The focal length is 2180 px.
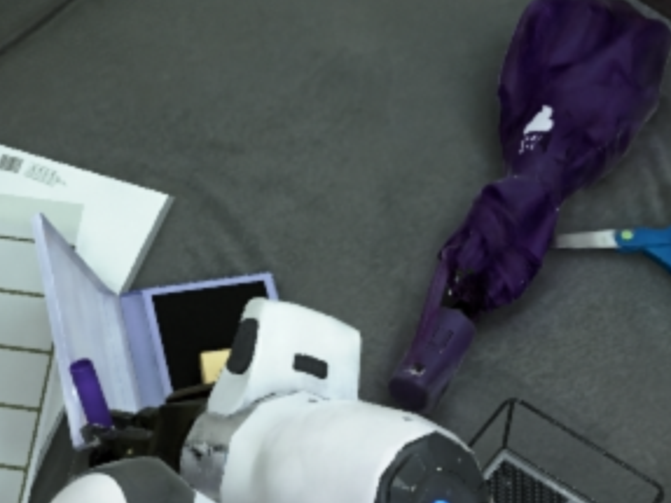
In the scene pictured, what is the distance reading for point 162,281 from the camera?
1.624m

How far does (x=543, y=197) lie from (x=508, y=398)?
0.526 feet

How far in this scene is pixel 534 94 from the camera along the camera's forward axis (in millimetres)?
1697

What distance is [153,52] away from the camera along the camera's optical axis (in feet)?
5.809

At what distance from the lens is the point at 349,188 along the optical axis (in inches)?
66.91

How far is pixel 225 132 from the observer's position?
172.5cm

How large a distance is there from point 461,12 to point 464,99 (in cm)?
9.8

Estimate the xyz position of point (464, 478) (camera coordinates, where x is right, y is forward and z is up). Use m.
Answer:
(0.059, 0.999, -0.104)

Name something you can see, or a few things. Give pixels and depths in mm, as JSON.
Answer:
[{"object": "purple umbrella", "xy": [569, 106], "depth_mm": 1678}]

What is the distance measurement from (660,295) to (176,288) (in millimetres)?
366

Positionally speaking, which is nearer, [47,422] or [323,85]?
[47,422]

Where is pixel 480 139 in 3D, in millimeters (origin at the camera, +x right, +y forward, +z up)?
(115, 1739, 89)

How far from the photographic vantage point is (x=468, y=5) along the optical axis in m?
1.833

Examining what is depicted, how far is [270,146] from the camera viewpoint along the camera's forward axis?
5.629 ft

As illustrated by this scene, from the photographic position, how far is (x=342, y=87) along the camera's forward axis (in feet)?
5.786

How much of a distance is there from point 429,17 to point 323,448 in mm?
862

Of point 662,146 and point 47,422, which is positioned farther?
point 662,146
